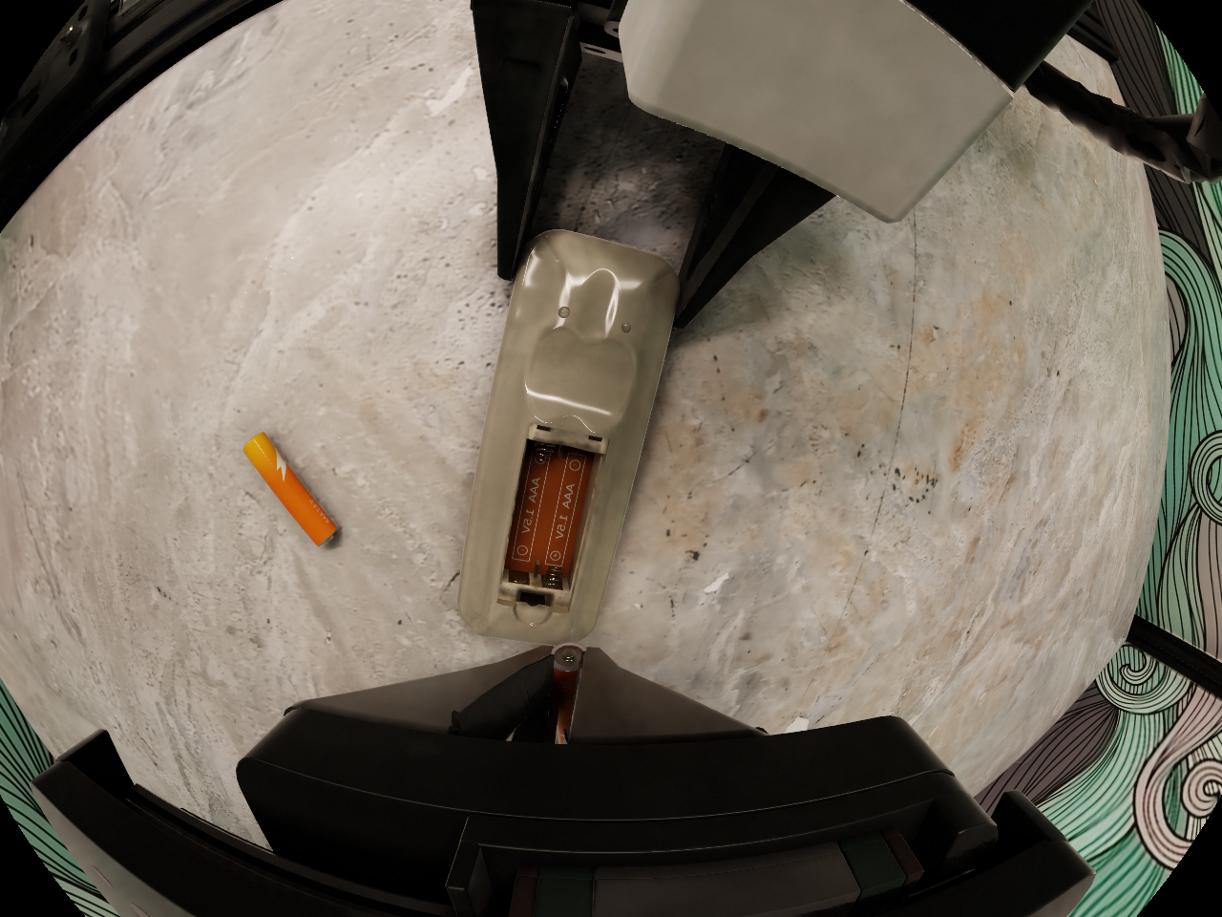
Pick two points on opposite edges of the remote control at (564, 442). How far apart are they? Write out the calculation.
True span ≈ 4.7 cm
Opposite edges: (484, 423), (639, 460)
Apparent span = sqrt((639 - 484)^2 + (460 - 423)^2) = 159 px
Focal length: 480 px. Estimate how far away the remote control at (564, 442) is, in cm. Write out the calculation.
Distance = focal length * true span / apparent span = 480 * 4.7 / 159 = 14.2 cm
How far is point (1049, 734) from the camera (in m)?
0.337
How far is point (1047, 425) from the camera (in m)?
0.205
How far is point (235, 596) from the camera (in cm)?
14.6
